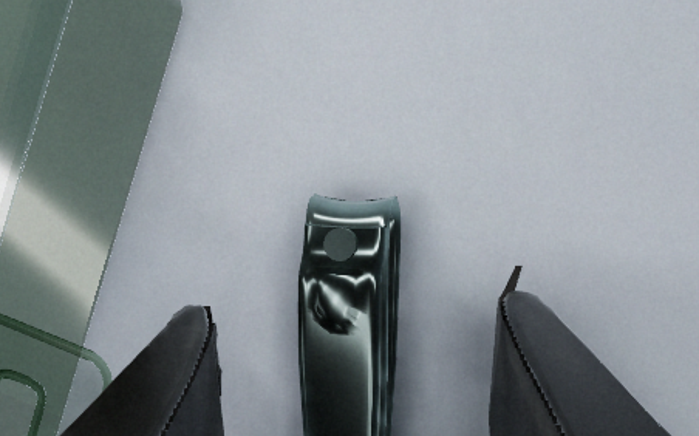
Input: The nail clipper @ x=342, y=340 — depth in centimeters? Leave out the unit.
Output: 11
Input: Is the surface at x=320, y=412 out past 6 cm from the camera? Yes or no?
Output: yes
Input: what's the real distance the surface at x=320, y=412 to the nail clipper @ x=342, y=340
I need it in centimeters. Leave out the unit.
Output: 1
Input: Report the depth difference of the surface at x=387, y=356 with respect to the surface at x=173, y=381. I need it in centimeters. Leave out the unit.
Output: 3
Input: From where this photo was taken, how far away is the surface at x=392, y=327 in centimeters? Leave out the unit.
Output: 11
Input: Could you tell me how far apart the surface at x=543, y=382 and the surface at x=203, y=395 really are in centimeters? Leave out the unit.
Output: 3
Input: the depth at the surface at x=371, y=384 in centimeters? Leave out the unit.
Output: 11
